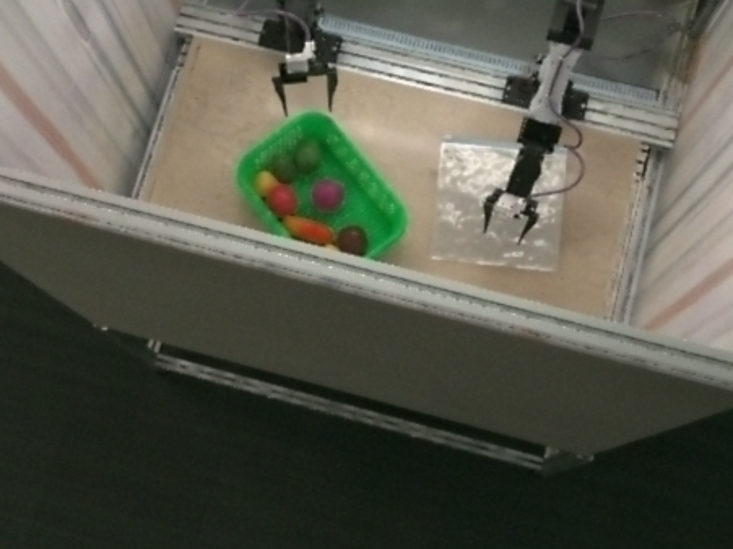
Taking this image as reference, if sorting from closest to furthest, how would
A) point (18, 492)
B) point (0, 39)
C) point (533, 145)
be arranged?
point (0, 39) → point (533, 145) → point (18, 492)

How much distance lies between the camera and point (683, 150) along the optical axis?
215.3cm

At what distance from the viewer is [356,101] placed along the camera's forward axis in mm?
2292

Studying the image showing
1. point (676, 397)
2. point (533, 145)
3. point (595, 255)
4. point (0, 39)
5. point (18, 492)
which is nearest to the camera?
point (676, 397)

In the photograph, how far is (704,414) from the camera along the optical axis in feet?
4.331

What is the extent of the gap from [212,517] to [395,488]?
1.866ft

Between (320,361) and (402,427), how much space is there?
962mm

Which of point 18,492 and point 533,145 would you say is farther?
point 18,492

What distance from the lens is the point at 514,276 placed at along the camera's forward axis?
2.168 m

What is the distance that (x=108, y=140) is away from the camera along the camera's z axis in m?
2.109

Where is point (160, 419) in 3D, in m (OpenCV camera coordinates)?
(-0.646, 0.455, 2.878)

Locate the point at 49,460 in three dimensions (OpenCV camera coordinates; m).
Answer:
(-0.988, 0.580, 2.849)

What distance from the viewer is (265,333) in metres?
1.645

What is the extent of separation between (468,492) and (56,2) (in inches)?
71.19

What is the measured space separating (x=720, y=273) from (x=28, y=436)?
84.76 inches

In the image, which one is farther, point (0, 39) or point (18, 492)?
point (18, 492)

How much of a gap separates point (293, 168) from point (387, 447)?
3.421ft

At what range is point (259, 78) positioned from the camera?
2313 mm

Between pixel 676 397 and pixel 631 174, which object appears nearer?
pixel 676 397

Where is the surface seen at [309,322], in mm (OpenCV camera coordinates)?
(-88, 74, 1435)

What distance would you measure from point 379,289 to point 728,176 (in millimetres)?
845

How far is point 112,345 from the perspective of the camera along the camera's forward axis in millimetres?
2945

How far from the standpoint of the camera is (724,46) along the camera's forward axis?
204.6 cm
